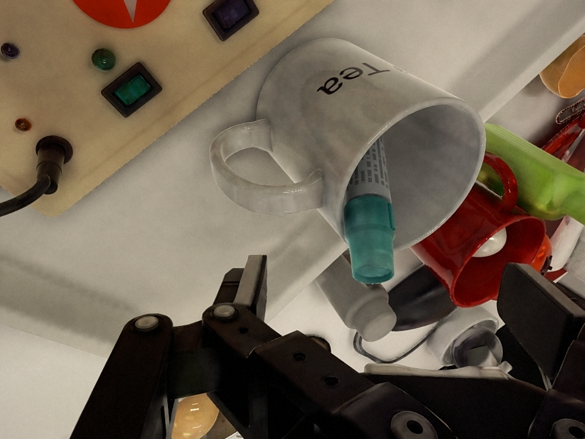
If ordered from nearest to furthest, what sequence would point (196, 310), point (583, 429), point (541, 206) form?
1. point (583, 429)
2. point (541, 206)
3. point (196, 310)

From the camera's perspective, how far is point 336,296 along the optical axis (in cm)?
33.4

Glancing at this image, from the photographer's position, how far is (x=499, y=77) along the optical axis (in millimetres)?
293

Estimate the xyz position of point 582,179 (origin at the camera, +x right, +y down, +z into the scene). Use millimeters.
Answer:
(194, -27, 285)

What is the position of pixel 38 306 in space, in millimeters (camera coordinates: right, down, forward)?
(-143, 49, 239)

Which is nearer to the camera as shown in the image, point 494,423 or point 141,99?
point 494,423

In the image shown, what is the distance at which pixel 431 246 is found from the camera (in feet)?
1.070

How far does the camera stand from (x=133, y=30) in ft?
0.558

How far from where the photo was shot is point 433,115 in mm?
222

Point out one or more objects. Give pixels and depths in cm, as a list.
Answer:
- white mug (320, 147): 18.9 cm

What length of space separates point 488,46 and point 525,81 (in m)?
0.035

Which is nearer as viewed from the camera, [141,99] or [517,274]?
[517,274]

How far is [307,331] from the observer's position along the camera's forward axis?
410 mm

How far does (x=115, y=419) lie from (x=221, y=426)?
13.77 inches

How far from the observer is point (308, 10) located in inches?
7.70

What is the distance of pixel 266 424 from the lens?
0.304 feet

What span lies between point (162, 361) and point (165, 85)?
0.439 feet

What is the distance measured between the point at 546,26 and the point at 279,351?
0.312m
